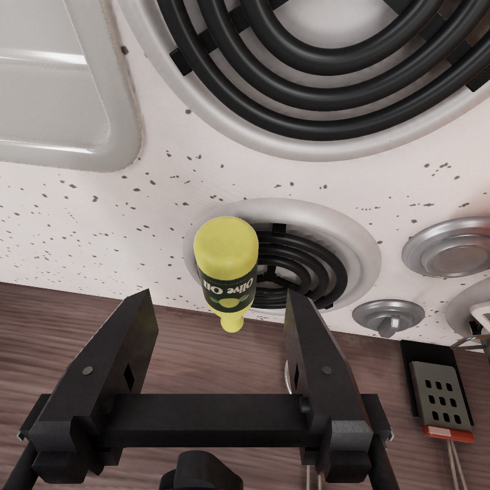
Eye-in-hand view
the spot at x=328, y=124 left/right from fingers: 4.1cm right
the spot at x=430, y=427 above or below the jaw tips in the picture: below
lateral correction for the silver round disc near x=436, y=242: right
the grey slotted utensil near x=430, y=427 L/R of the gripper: right
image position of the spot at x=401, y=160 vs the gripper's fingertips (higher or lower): higher
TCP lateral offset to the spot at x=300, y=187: 3.9cm right
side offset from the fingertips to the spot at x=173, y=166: 2.7cm left
